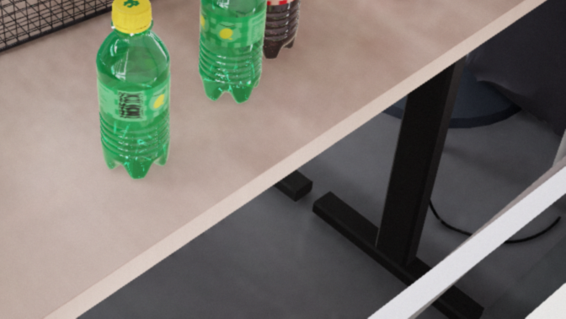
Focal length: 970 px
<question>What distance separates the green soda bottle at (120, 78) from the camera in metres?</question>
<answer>0.743</answer>
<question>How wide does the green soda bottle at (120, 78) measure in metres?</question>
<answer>0.057</answer>
